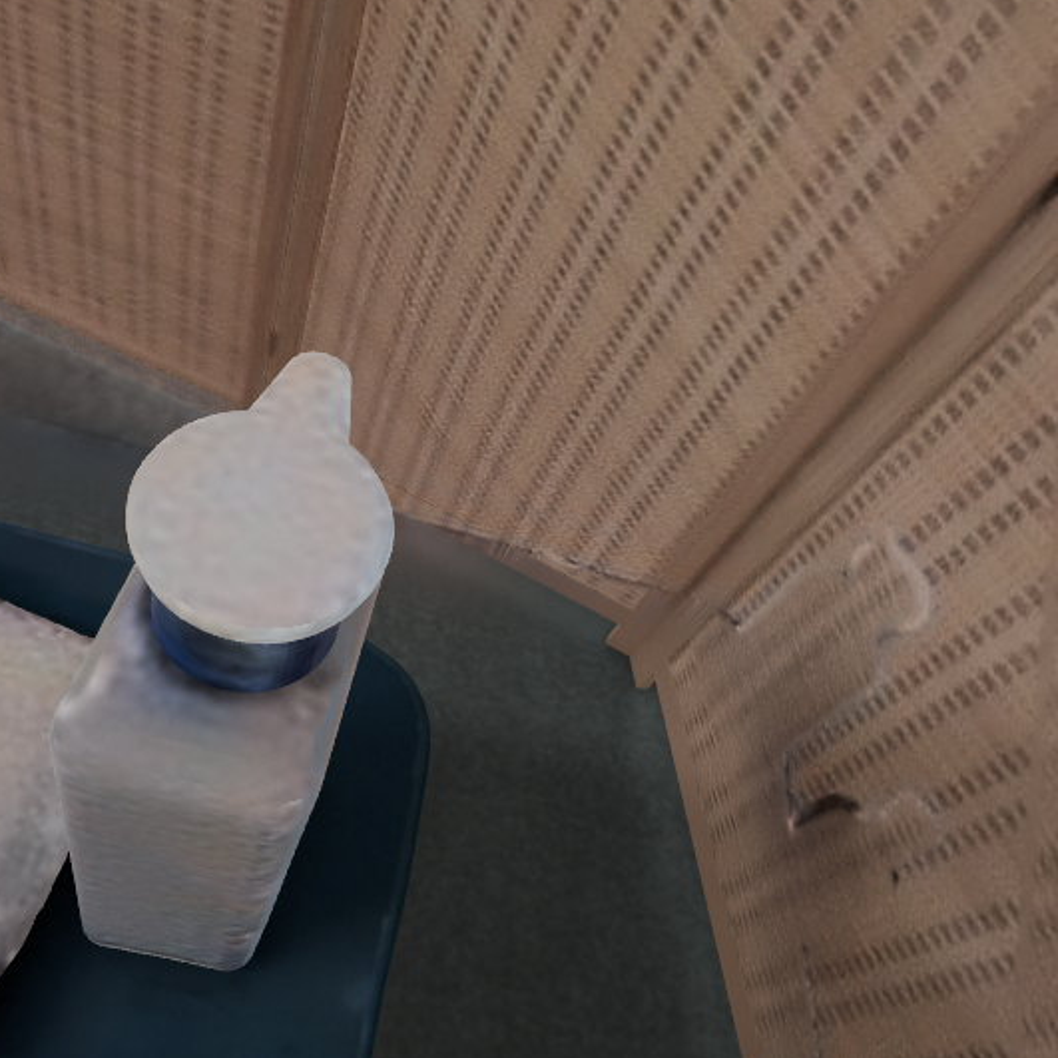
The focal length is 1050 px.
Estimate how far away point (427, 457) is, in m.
1.15
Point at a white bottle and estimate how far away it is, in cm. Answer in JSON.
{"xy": [154, 841], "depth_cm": 19.4}
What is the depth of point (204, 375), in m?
1.20
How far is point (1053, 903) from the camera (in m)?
0.65
